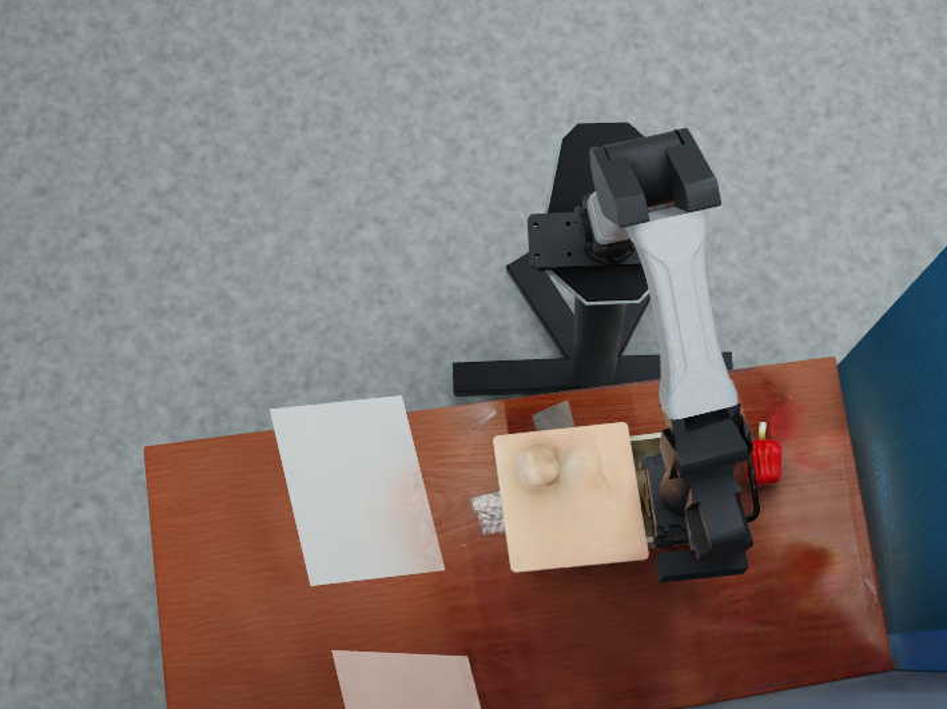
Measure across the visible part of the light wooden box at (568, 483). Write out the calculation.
Physical size ≈ 15.8 cm
Edge pixels: (562, 428), (579, 565)
Size in the image = sqrt((579 - 562)^2 + (565 - 428)^2) = 138 px
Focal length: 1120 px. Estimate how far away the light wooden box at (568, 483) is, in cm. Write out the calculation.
Distance = focal length * physical size / size in the image = 1120 * 15.8 / 138 = 128.2 cm
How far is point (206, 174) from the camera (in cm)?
221.4
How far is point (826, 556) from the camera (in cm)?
137.6
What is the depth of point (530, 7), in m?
2.314
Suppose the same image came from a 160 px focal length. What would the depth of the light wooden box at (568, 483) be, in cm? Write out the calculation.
Distance = focal length * physical size / size in the image = 160 * 15.8 / 138 = 18.3 cm
